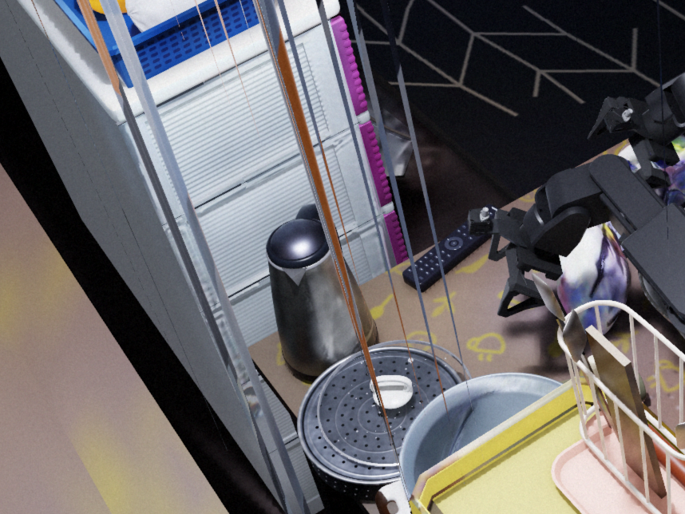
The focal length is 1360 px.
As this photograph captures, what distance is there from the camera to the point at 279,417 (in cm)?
253.1

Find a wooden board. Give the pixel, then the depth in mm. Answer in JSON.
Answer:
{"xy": [605, 358], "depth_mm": 1130}

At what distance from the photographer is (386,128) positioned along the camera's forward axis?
3.496 m

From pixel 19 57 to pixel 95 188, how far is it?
30.5 centimetres

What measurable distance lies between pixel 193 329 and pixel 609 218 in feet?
3.326

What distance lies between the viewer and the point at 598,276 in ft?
6.471

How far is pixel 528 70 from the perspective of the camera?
3537mm

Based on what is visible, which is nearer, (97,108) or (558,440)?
(558,440)

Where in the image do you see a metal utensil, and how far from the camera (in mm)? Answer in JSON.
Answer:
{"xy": [578, 342], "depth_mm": 1164}

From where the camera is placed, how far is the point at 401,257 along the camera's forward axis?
2442mm

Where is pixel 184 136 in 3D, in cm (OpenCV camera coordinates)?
(-24.0, -18.3, 206.3)

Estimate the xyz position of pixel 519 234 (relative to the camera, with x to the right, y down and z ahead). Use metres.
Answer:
(0.232, -0.030, 1.785)

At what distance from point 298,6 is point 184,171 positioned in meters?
0.306

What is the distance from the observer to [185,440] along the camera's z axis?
9.668 ft

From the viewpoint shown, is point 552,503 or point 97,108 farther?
point 97,108

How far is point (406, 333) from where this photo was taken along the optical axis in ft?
6.720

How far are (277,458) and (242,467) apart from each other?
297mm

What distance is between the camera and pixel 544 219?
175.0cm
